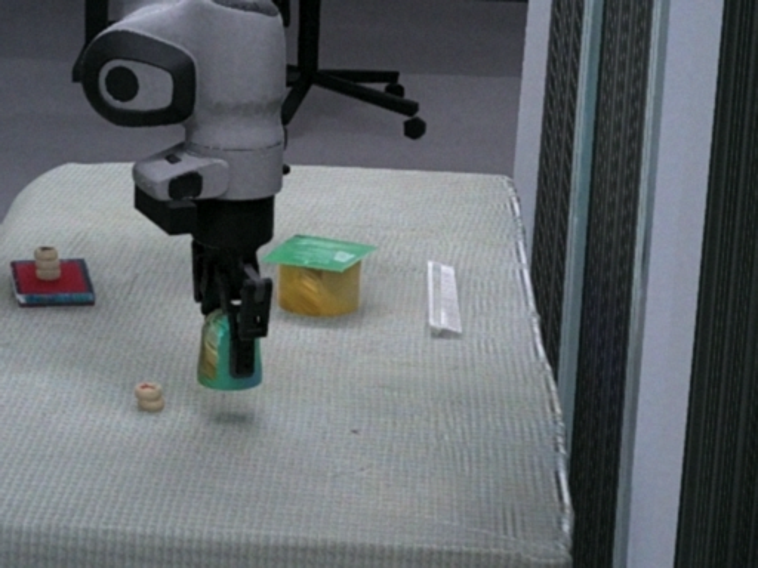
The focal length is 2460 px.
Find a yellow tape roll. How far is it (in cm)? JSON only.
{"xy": [332, 295], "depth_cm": 255.8}
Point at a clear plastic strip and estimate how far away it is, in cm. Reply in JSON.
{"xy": [444, 315], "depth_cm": 255.5}
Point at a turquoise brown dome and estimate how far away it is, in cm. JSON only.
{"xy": [216, 361], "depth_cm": 223.4}
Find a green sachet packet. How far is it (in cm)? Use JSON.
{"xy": [302, 255], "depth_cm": 256.8}
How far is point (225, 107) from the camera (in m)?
2.142
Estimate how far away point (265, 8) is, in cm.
214.2
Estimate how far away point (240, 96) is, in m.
2.138
